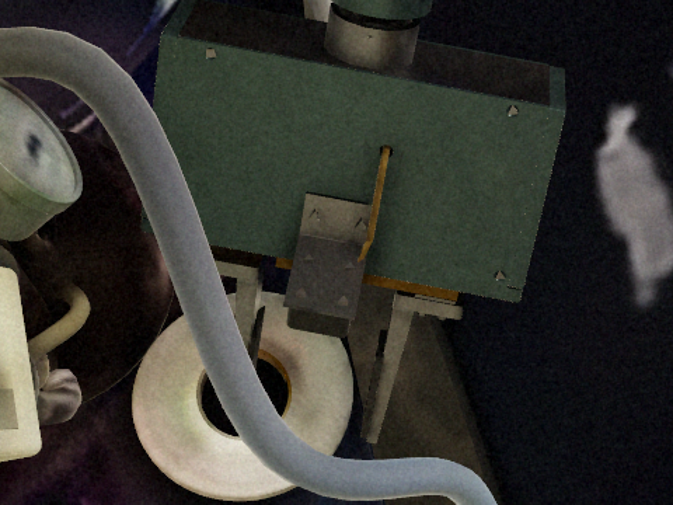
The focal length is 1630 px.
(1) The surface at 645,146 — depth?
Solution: approx. 71.6 cm
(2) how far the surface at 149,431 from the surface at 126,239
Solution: approx. 8.7 cm
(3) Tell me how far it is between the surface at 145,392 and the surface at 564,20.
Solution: approx. 24.9 cm
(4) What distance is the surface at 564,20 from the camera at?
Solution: approx. 73.0 cm
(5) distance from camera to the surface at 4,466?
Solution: approx. 71.7 cm
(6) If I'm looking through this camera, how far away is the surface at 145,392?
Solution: approx. 71.1 cm
